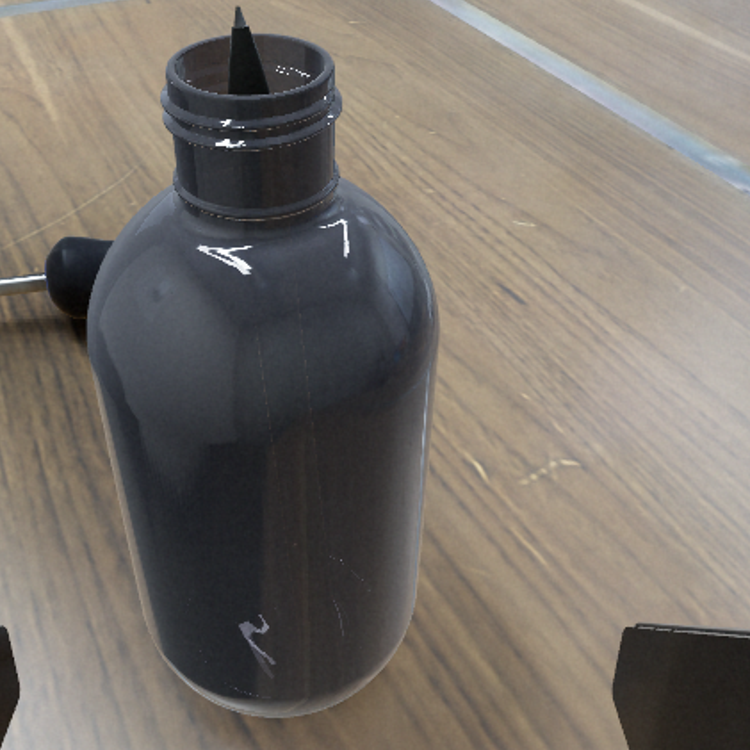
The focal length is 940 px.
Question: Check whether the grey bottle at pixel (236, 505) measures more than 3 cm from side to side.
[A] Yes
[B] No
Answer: A

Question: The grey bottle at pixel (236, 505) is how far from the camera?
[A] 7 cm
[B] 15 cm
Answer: B

